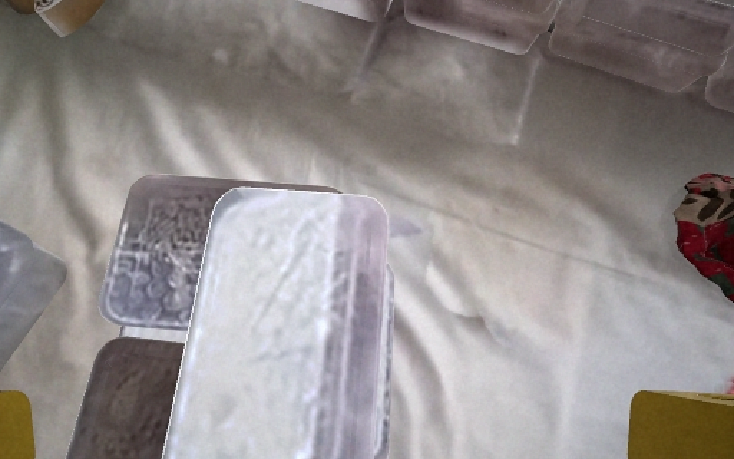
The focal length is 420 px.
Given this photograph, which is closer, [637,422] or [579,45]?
[637,422]

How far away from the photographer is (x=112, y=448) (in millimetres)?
212

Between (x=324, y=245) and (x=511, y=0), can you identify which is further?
(x=511, y=0)

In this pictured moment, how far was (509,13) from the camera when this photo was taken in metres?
0.348

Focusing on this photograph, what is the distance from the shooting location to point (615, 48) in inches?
13.76

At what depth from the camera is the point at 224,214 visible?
0.198 metres

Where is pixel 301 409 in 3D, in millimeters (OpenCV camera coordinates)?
(-27, 74, 174)

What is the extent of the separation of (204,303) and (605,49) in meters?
0.372

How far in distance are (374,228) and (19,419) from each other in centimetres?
14.5

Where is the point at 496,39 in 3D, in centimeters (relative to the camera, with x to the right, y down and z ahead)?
(11.6, -16.9, 37.9)

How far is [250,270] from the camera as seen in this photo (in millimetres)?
192

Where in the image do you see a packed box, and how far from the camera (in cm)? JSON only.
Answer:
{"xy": [271, 389], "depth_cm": 17.6}

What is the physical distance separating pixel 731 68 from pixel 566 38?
12.5 centimetres

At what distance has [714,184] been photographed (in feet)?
1.015

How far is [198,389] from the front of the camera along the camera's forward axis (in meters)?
0.177

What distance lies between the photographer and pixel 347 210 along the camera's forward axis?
199 mm

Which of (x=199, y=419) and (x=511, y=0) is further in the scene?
(x=511, y=0)
